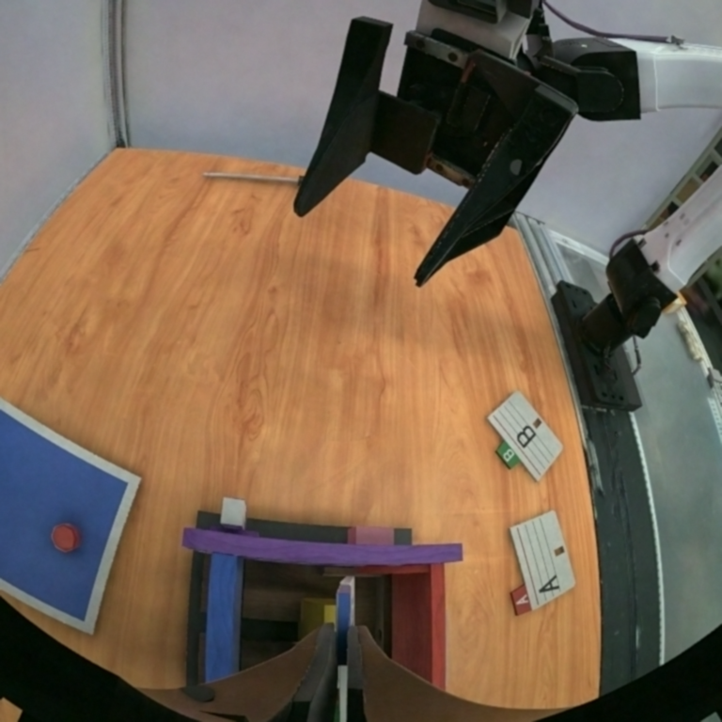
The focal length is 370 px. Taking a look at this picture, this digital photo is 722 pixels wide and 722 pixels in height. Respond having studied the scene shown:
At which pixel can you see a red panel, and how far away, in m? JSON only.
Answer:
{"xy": [430, 658], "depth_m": 0.142}

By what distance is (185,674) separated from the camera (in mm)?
175

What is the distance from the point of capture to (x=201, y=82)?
1.426 ft

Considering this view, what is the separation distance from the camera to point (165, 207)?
15.73 inches

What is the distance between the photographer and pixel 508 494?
1.042ft

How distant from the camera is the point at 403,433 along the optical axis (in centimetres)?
32.5

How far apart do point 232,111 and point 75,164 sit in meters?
0.271

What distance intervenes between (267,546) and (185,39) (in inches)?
25.62

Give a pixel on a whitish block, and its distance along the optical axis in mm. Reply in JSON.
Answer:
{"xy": [234, 518], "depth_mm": 179}

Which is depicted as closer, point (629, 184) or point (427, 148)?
point (427, 148)

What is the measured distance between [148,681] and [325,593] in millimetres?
156

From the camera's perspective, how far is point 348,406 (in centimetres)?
32.5

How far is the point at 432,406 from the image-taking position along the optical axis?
13.70 inches

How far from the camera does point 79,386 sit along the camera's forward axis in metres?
0.262

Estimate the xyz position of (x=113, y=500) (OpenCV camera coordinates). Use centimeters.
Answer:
(-18.3, 10.3, 21.8)

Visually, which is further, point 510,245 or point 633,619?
point 510,245

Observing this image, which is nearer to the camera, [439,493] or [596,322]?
[439,493]

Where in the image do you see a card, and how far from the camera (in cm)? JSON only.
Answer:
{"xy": [533, 549], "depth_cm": 28.8}

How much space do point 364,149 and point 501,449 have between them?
28.9cm

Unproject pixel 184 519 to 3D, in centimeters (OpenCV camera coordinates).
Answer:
(-13.2, 11.8, 23.8)
